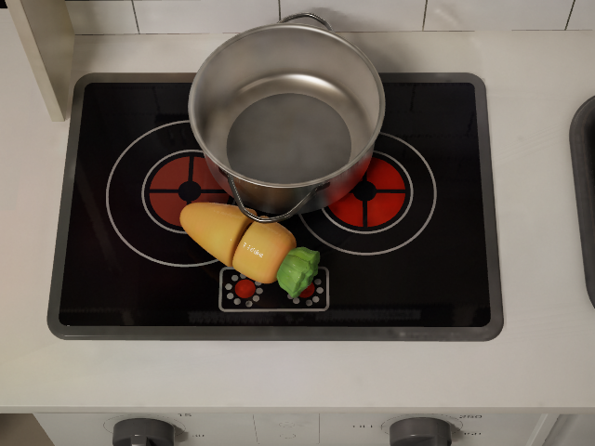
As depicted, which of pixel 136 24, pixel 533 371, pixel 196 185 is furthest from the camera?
pixel 136 24

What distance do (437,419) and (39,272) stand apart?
0.264m

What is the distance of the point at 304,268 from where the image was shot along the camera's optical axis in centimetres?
68.7

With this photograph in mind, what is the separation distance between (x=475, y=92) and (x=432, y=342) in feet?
0.592

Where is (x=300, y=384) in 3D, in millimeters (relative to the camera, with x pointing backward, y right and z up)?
(-692, 2, -95)

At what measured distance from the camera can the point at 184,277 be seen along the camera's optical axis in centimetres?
72.2

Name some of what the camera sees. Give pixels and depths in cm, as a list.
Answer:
- silver metal pot [287,95]: 78.0 cm

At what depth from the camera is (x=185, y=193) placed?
2.456 feet

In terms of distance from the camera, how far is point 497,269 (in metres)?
0.720

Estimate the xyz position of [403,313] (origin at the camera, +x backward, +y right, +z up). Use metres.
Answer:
(-0.708, 0.064, -0.055)

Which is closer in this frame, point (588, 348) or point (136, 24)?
point (588, 348)

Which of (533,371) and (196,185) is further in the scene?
(196,185)

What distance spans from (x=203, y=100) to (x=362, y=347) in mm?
187

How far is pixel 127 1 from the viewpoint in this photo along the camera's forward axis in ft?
2.563

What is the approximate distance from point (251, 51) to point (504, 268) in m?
0.213

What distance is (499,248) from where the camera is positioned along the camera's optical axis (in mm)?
731

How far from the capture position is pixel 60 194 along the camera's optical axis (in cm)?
75.5

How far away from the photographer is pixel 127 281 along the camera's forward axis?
721 millimetres
